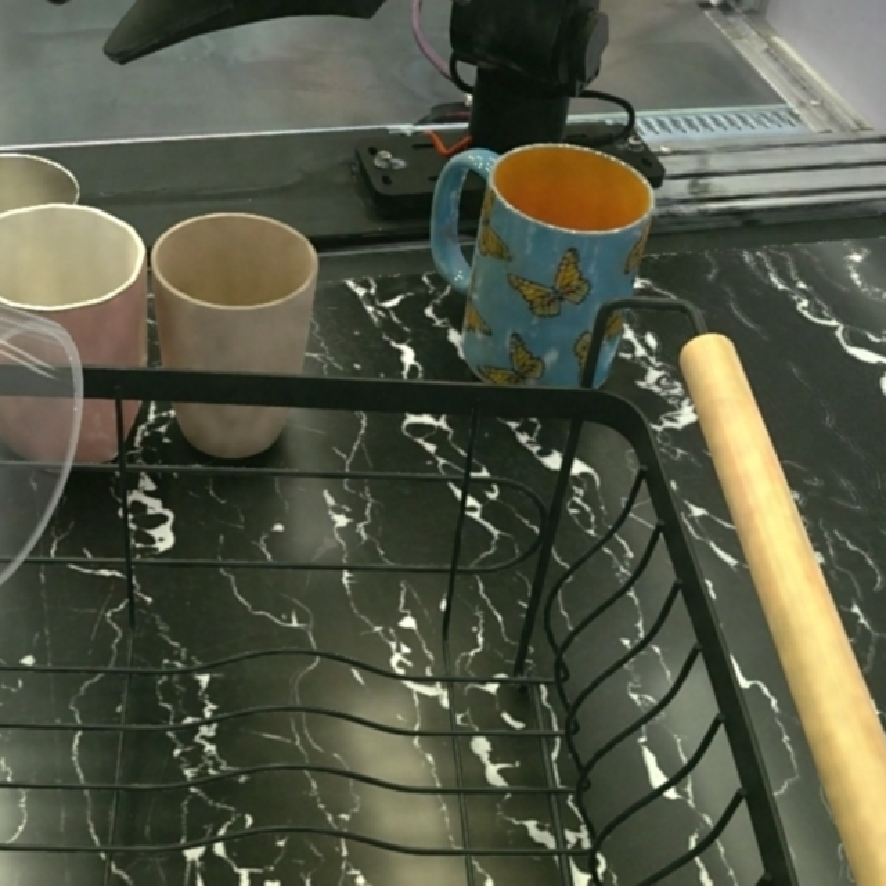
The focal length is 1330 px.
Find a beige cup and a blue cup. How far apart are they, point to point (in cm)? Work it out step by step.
Beige cup: pixel (213, 272), depth ≈ 67.3 cm
Blue cup: pixel (558, 248), depth ≈ 65.8 cm
Offset in the image plane ≈ 17.2 cm
Depth offset = 67.3 - 65.8 = 1.5 cm
Total distance = sqrt(offset in the image plane^2 + depth offset^2) = sqrt(17.2^2 + 1.5^2) = 17.3 cm
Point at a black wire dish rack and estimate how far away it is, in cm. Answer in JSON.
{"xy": [774, 522], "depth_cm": 38.4}
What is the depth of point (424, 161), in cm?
87.0
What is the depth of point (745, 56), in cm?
106.7
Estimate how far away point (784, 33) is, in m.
1.122
